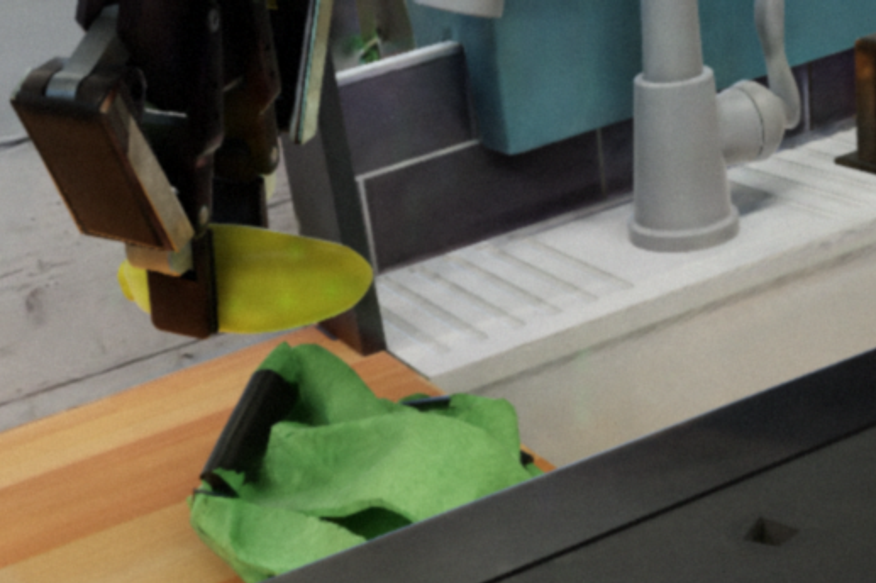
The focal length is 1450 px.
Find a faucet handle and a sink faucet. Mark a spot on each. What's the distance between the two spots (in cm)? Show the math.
Faucet handle: pixel (785, 102), depth ≈ 66.3 cm
Sink faucet: pixel (681, 53), depth ≈ 62.8 cm
Difference in the image plane ≈ 5.9 cm
Depth difference = 66.3 - 62.8 = 3.5 cm
Distance = √(difference in the image plane² + depth difference²) = √(5.9² + 3.5²) = 6.9 cm
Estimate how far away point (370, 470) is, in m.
0.44
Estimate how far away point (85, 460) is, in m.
0.58
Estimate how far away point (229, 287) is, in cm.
44.7
